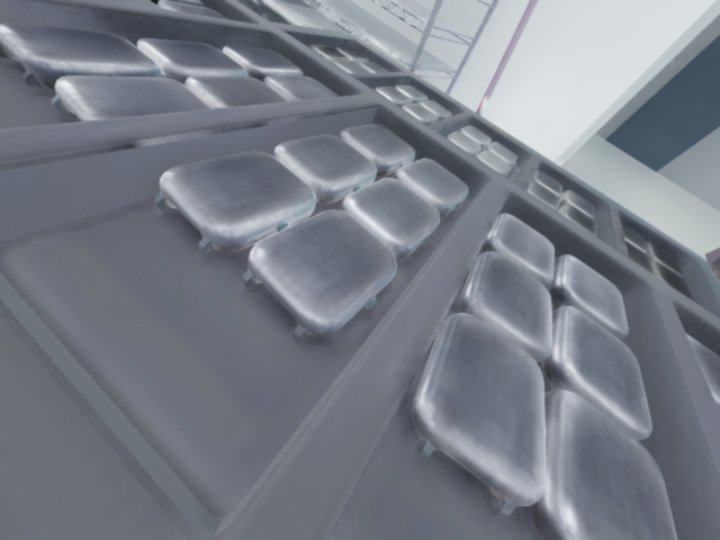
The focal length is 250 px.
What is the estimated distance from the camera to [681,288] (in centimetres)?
23.5

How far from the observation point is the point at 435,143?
0.162 metres

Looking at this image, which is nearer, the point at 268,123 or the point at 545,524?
the point at 545,524

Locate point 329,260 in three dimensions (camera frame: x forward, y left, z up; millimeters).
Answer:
(81, 10, 3)

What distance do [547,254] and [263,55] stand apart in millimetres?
217

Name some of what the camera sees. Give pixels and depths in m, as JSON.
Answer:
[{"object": "grey rounded square", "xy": [353, 268], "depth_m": 0.083}]

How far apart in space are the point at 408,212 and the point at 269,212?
6.1cm

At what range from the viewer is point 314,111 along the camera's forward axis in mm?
127

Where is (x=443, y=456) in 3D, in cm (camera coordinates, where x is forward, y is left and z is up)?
(7.0, -2.3, -5.1)

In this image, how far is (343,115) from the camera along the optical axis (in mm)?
143

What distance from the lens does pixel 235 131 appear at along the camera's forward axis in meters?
0.095

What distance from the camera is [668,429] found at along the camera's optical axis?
0.090 meters

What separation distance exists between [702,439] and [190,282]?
16.7 cm

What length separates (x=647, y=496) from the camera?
70 mm

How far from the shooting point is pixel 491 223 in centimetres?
11.9

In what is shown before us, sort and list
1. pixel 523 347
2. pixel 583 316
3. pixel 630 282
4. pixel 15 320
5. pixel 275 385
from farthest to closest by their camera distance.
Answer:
pixel 630 282 > pixel 583 316 > pixel 523 347 > pixel 275 385 > pixel 15 320

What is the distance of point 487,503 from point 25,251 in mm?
136

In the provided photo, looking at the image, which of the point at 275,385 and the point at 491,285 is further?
the point at 491,285
